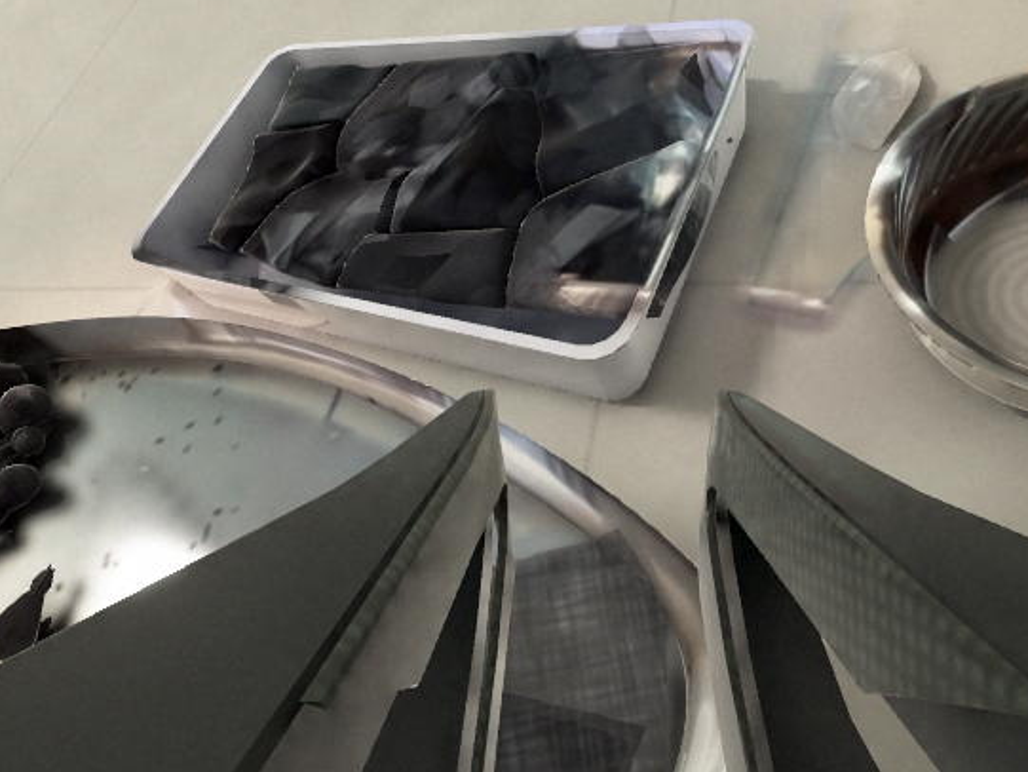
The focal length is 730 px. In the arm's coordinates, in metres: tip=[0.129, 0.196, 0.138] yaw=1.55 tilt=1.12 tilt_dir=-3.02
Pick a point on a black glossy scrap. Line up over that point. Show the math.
Black glossy scrap: pixel (303, 248)
Spot straight below the gripper: (683, 587)
Offset right in the picture ≈ -0.215 m
Offset up in the picture ≈ 0.237 m
Picture right, in the arm's axes = (cos(yaw), sin(yaw)) = (cos(1.55), sin(1.55)) = (0.021, 1.000)
Picture up, in the arm's axes = (-sin(yaw), cos(yaw)) = (-1.000, 0.021)
Move = offset right × picture right + offset up × picture up = -0.215 × (0.021, 1.000) + 0.237 × (-1.000, 0.021) = (-0.242, -0.210) m
New position = tip + move = (0.129, 0.196) + (-0.242, -0.210) = (-0.113, -0.014) m
Length of the move = √((-0.242)² + (-0.210)²) = 0.320 m
Lined up before the move (within 0.02 m)? 0.320 ≥ 0.02, so no
